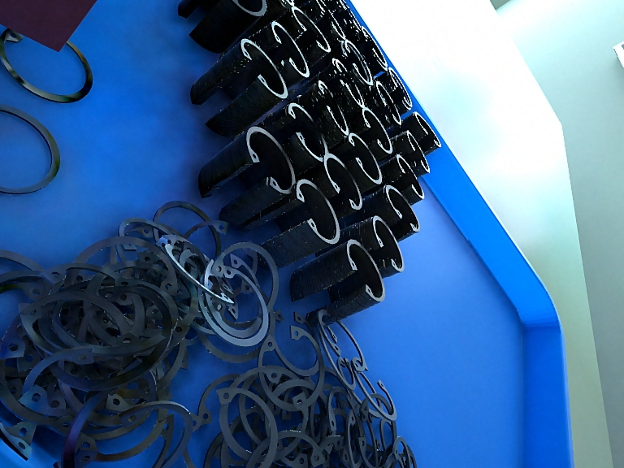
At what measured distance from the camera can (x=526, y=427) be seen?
0.39 m

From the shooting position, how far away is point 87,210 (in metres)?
0.18

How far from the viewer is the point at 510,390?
1.314 ft

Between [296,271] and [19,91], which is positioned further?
[296,271]

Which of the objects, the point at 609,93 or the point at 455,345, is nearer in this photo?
the point at 455,345

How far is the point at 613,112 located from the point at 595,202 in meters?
0.39

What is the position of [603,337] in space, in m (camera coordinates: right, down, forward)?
(0.459, 0.163, 0.757)

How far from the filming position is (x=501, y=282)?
1.531 feet

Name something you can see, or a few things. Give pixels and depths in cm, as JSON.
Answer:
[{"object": "dark ring", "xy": [55, 153], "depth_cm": 18.1}]

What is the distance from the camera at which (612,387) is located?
68.4 cm

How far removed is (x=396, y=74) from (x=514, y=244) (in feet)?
0.63

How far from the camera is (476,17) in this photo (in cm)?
90.6

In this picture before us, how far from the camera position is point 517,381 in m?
0.42

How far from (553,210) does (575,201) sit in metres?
0.35

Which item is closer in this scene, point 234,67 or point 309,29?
point 234,67

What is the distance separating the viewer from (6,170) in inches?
6.56

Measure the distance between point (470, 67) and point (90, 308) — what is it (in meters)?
0.71

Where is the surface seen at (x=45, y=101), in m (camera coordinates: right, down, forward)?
(-0.104, -0.051, 0.187)
